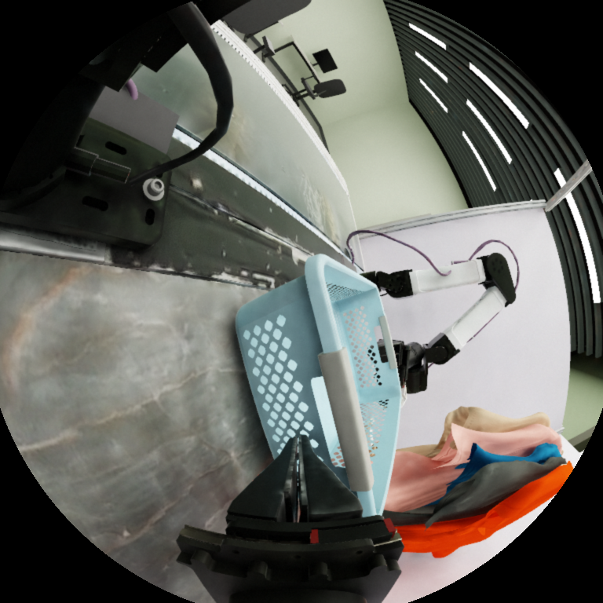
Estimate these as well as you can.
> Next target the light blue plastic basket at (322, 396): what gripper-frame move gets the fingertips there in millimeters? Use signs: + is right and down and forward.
(+28, -3, +143)
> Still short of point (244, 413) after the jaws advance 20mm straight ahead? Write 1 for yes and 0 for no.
1
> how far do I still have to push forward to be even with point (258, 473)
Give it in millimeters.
35
